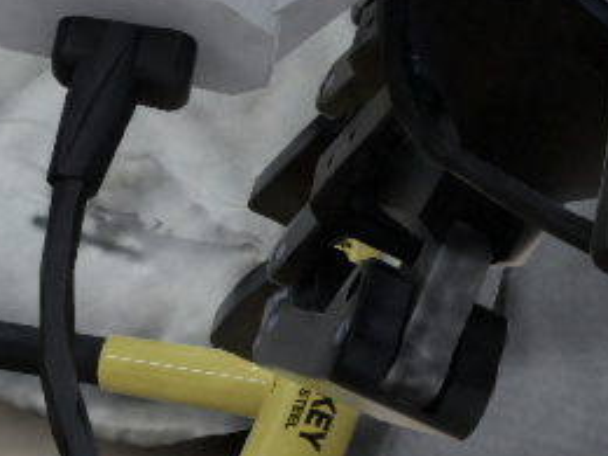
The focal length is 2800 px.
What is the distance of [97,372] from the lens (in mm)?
624

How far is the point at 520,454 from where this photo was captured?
23.96 inches

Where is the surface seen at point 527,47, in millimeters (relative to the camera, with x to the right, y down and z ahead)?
(34, -28, 433)

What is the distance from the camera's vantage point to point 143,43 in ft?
1.233

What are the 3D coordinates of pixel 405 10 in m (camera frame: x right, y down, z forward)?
(0.016, -0.033, 0.431)

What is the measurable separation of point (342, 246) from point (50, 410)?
0.281 m

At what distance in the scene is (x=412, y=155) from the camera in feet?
1.589

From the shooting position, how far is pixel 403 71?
42.5 centimetres

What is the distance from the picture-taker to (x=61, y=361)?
0.352 metres

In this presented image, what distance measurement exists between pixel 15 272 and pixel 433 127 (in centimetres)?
24.3

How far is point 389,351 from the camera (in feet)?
1.525

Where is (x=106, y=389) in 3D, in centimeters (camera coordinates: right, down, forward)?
(-4.4, 3.6, 62.6)

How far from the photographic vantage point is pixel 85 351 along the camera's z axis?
2.051 feet

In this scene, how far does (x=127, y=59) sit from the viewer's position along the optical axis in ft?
1.227
